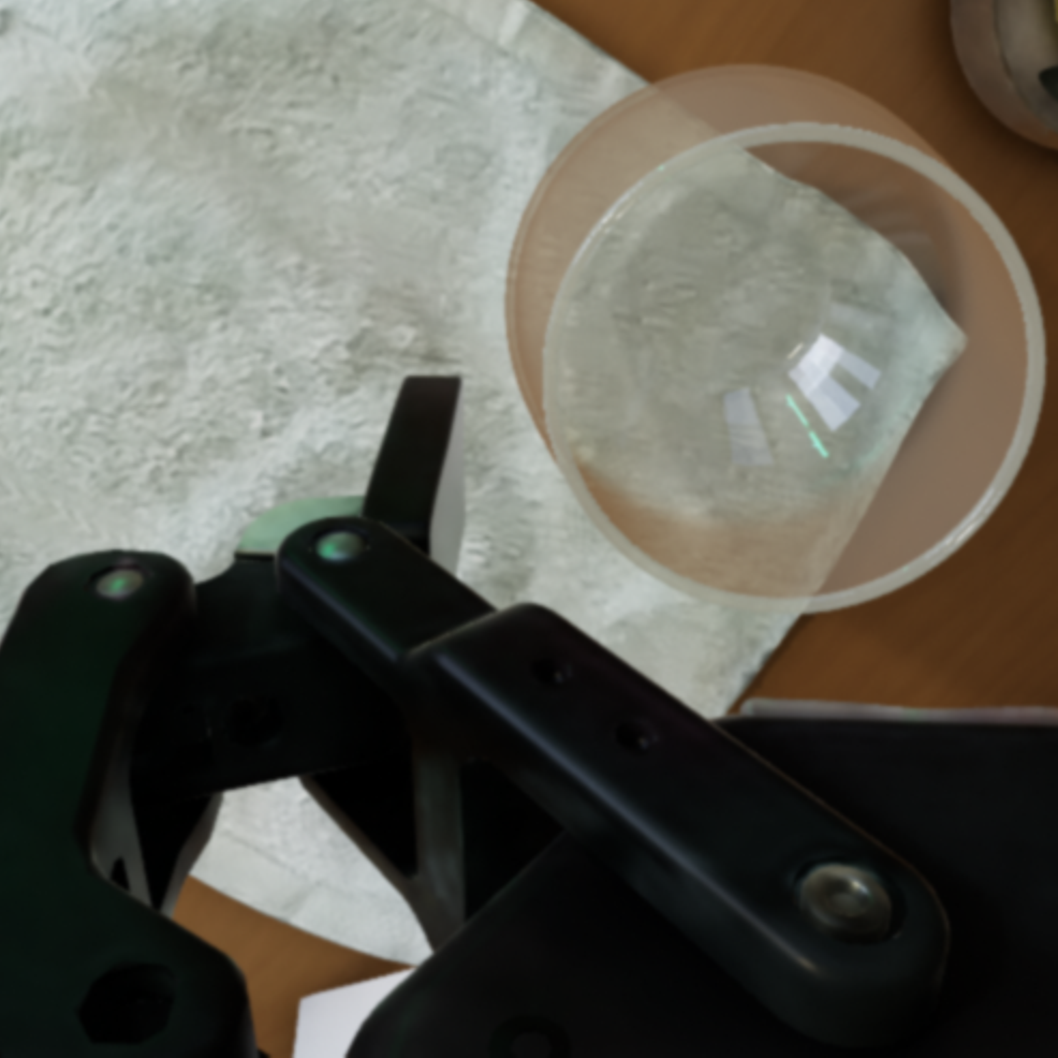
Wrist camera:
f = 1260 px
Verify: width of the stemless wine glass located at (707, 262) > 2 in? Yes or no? Yes
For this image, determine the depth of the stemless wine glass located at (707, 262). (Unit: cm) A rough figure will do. 27
